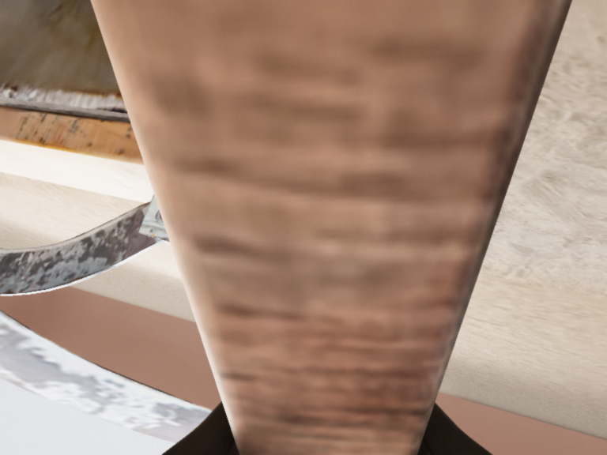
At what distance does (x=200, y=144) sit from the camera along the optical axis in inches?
1.26

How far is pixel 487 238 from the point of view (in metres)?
0.038

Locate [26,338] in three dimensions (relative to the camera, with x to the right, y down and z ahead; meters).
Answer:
(-0.082, 0.033, 0.136)

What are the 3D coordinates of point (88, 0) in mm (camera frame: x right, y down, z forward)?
(-147, -156, 315)

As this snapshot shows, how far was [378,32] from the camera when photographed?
0.026m

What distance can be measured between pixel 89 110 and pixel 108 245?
0.084 metres

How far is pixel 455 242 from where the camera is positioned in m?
0.037

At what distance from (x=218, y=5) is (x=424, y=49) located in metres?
0.012

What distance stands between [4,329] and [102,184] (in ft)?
0.722

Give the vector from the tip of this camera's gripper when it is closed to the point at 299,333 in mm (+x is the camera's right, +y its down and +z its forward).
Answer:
(-6, -27, -66)

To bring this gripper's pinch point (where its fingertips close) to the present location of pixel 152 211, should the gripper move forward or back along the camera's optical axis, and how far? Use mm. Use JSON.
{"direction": "forward", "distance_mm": 179}

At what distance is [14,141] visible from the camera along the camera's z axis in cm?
30.0

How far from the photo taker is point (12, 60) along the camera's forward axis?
318 millimetres

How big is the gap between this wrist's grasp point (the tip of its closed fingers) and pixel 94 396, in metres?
0.093

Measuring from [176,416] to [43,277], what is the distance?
18.3 cm

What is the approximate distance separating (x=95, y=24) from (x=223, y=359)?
1.053 feet

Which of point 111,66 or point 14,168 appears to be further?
point 14,168

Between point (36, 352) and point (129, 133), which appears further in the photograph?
point (129, 133)

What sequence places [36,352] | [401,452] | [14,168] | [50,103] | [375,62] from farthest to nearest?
[14,168], [50,103], [36,352], [401,452], [375,62]

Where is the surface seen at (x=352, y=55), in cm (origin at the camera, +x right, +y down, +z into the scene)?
(0.3, -1.0, 2.7)

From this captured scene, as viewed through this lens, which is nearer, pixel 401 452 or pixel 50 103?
pixel 401 452

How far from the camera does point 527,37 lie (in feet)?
0.086

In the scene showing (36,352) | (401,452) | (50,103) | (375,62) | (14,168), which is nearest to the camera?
(375,62)

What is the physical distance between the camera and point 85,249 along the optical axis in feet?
0.974

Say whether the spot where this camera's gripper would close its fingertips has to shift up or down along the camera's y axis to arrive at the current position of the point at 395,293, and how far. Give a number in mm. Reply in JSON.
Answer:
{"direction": "up", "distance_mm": 32}

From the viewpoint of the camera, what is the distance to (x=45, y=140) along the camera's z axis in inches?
11.40
